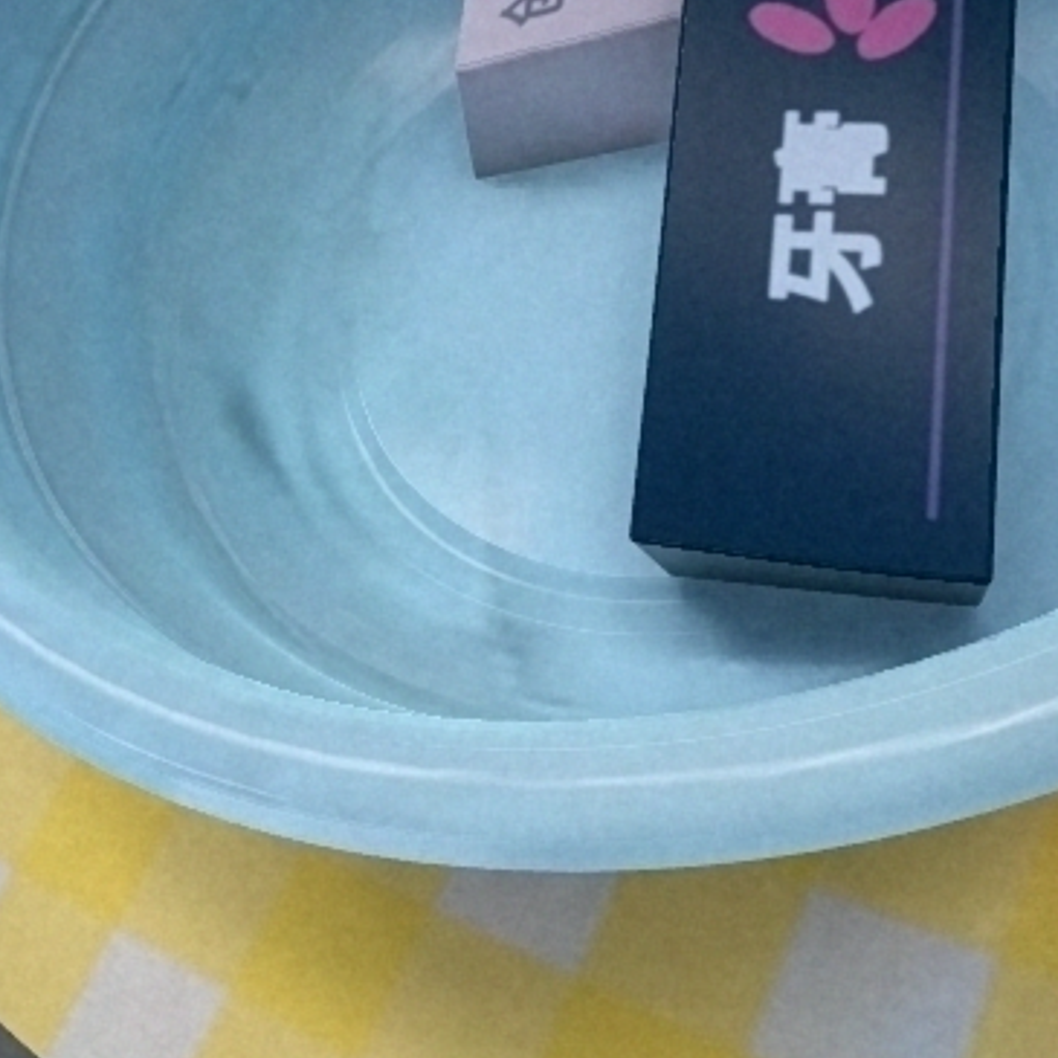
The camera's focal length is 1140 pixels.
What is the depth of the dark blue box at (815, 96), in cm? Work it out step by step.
Actual span ≈ 4.9 cm
Endpoints: (675, 91), (1011, 105)
Apparent span = √((1011 - 675)² + (105 - 91)²) = 336 px
Distance = focal length · actual span / apparent span = 1140 · 4.9 / 336 = 16.6 cm
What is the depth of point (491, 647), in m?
0.203
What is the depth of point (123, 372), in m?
0.226
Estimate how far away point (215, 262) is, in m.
0.256
